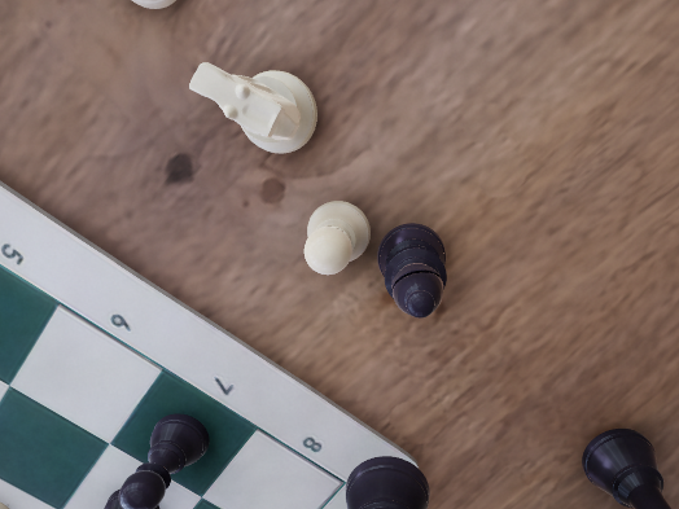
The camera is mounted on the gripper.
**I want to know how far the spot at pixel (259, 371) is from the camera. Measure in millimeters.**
It's about 152 mm away.

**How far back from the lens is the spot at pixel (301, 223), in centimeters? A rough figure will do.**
About 14 cm.

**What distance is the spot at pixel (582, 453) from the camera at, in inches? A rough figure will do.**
Estimated at 6 in.

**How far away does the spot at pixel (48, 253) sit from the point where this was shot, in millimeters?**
150 mm, roughly.

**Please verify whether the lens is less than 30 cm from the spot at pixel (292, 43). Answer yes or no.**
Yes

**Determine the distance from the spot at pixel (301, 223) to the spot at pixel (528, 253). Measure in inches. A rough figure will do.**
My estimate is 3 in.

